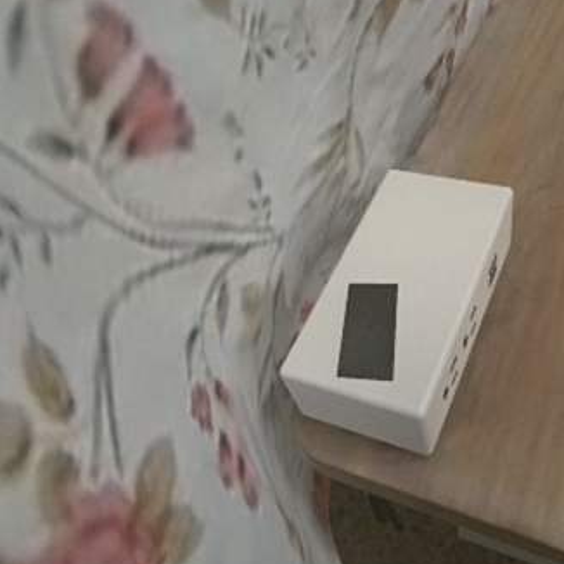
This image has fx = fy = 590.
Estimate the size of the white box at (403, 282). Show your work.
True span ≈ 14.2 cm
Edges: (349, 429), (443, 178)
Apparent span = √((443 − 349)² + (429 − 178)²) = 268 px
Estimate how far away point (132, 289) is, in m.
0.207
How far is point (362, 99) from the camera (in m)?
0.343
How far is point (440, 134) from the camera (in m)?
0.406
